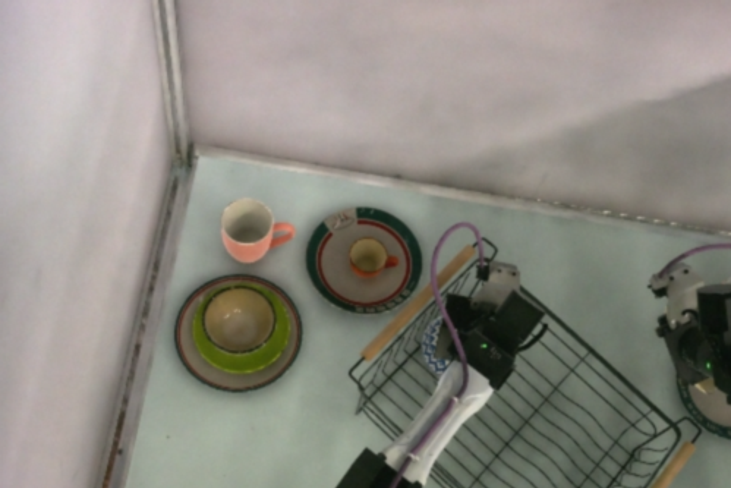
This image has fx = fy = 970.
A straight line from the black dish rack at pixel <684, 450> to the pink mug at pixel <240, 238> would be 2.6 feet long.
The plate at pixel <274, 368> has a width of 0.7 feet.
The bowl at pixel <227, 327> measures 0.4 feet across.
To fit around the pink mug at pixel <240, 238>, the fingers should spread 0.3 feet.
